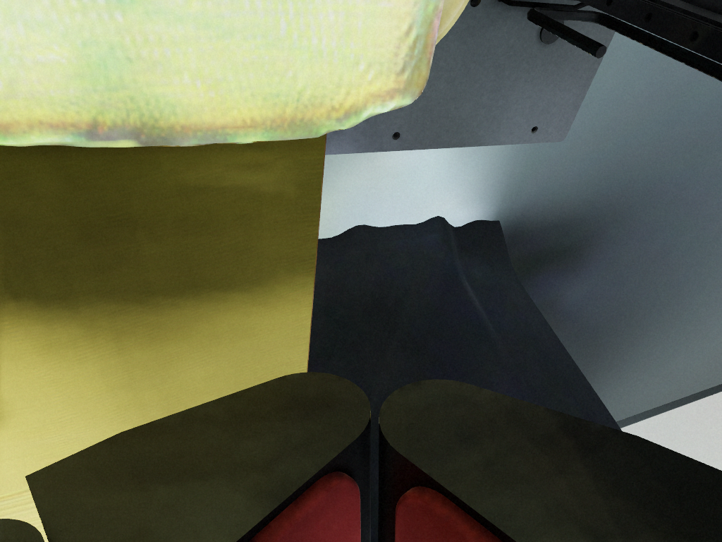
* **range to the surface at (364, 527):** 4 inches
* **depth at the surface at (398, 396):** 4 inches
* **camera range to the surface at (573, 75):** 22 inches
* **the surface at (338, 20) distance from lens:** 3 inches
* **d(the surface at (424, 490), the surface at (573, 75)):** 24 inches
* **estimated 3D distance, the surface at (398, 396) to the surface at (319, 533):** 1 inch
